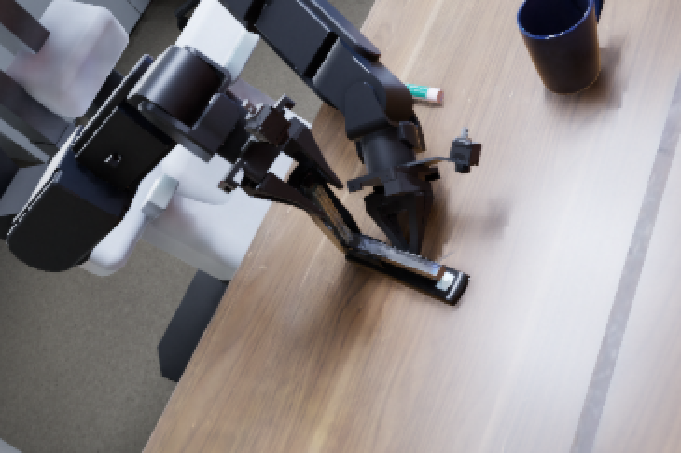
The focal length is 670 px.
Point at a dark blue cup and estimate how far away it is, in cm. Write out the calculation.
Pixel: (575, 58)
Endpoints: (520, 35), (598, 35)
Span in the image = 598 - 520 = 78 px
True span ≈ 8.4 cm
Distance from the camera = focal length * true span / span in the image = 670 * 8.4 / 78 = 72.2 cm
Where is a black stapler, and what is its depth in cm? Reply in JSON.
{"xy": [415, 278], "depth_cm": 73.9}
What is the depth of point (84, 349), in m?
2.211
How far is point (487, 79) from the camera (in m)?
0.848
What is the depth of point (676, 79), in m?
0.733
